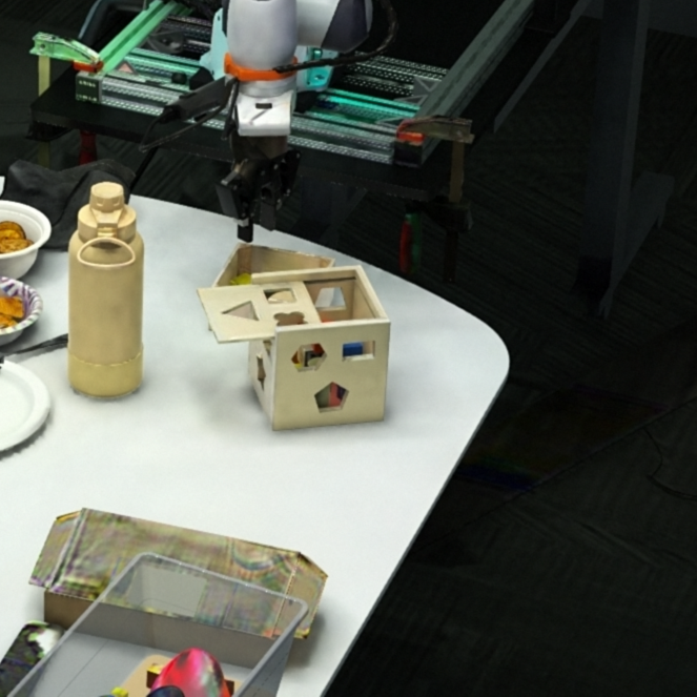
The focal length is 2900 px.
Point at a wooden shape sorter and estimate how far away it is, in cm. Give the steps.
Location: (278, 398)
Edges: (290, 270), (305, 427)
Span in the image = √((305 - 290)² + (427 - 270)²) = 158 px
Actual span ≈ 19.6 cm
Depth = focal length · actual span / span in the image = 2900 · 19.6 / 158 = 359.7 cm
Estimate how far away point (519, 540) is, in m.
4.600
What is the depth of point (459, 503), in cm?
467.6
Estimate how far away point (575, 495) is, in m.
4.717
